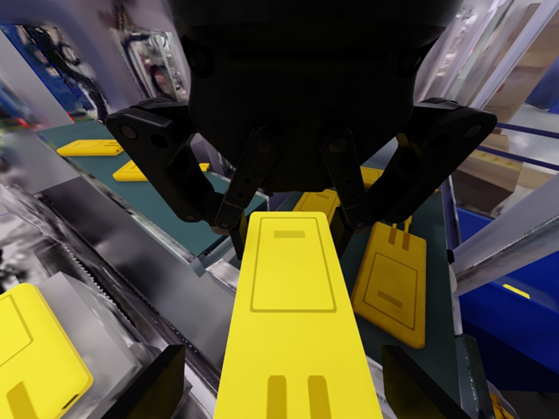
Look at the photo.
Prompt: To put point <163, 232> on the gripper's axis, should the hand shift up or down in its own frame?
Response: up

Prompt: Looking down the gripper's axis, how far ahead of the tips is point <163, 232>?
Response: roughly 0.171 m

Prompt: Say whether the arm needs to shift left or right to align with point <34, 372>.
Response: left

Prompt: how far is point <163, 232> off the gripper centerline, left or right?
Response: left: 0.183 m

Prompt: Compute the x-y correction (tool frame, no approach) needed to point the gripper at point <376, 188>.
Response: right: 0.061 m and up: 0.085 m

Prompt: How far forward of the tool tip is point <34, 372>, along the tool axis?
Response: roughly 0.042 m

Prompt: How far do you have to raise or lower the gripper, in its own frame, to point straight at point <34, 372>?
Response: down: 0.047 m

